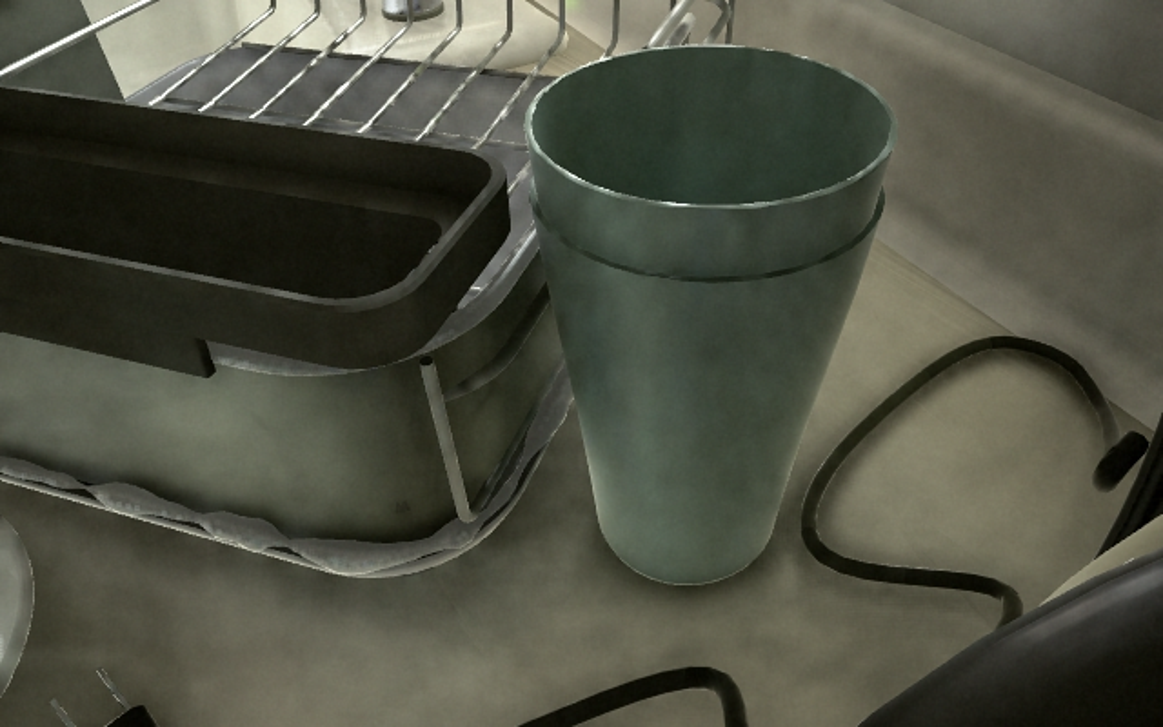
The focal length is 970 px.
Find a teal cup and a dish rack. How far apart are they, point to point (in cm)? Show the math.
Teal cup: pixel (640, 159), depth ≈ 28.0 cm
Dish rack: pixel (266, 215), depth ≈ 26.8 cm
Gap across the image ≈ 10.6 cm
Depth gap = 28.0 - 26.8 = 1.2 cm
Straight-line distance = √(gap across the image² + depth gap²) = √(10.6² + 1.2²) = 10.7 cm
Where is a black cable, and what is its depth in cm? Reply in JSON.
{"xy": [1129, 449], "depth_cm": 19.4}
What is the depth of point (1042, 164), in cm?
38.2
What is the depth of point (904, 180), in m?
0.456
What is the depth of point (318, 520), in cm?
26.5
